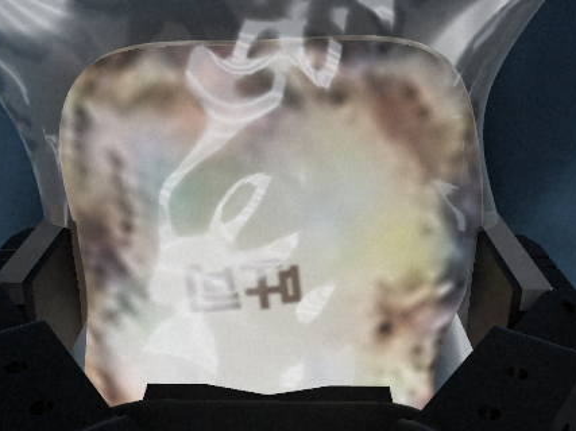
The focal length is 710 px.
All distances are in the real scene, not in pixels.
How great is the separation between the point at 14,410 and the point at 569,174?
12.8 cm

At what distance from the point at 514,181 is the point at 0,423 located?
0.400 ft

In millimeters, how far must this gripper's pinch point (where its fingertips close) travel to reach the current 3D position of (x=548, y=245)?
64

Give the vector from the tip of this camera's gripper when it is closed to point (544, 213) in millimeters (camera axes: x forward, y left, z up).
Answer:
(8, -61, 7)

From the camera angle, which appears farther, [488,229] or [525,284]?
[488,229]

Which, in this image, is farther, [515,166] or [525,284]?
[515,166]

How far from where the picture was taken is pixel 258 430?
82mm

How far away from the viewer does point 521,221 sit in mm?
164

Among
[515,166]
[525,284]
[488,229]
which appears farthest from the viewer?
[515,166]

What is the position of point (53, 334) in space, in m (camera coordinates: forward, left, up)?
(0.089, 0.029, -0.015)

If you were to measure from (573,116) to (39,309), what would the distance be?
11.5 centimetres

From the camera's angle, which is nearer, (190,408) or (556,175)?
(190,408)

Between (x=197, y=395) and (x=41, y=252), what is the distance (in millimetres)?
50

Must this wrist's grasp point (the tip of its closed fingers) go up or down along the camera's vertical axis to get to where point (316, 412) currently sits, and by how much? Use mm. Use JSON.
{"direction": "down", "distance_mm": 17}

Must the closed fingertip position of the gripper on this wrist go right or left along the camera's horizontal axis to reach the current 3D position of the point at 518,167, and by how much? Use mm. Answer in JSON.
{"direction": "right", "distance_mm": 54}

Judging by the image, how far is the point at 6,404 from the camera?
0.249 feet

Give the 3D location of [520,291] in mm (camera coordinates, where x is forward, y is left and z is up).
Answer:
(115, -37, -12)

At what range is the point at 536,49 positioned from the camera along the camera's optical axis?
5.87 inches

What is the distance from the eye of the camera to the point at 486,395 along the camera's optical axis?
0.258 ft

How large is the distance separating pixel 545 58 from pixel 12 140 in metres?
0.12

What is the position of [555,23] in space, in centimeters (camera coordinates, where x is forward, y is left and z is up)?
(14.7, -5.5, 4.0)

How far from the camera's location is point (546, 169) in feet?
0.52

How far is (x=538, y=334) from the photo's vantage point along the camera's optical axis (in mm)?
100

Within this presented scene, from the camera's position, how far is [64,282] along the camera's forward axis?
0.13 m

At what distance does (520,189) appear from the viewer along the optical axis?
161mm

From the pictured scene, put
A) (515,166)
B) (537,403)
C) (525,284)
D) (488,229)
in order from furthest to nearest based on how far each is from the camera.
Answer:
(515,166) > (488,229) > (525,284) > (537,403)

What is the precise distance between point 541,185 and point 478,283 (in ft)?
0.13
